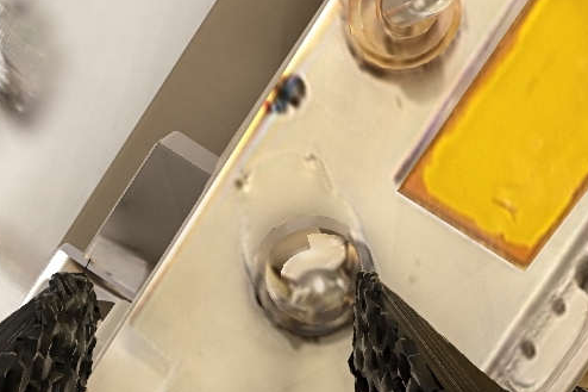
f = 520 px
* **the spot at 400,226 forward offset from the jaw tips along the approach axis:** 2.1 cm
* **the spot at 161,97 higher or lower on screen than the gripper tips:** higher
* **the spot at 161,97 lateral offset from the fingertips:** left 5.1 cm
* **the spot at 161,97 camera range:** 32.4 cm
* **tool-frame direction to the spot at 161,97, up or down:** down
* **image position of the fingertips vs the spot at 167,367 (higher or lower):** higher
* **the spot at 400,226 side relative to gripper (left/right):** right
